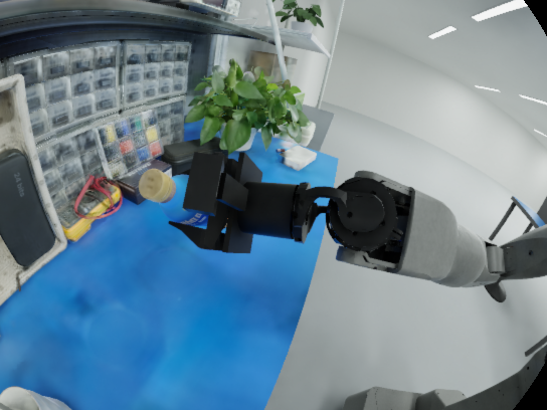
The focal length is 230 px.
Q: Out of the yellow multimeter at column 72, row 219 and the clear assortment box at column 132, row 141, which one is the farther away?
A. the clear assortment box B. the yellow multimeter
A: A
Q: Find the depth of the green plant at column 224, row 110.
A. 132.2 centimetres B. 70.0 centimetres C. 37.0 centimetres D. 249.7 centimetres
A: B
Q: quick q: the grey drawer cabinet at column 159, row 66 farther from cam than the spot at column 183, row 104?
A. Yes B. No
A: B
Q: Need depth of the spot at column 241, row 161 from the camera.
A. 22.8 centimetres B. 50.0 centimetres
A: A
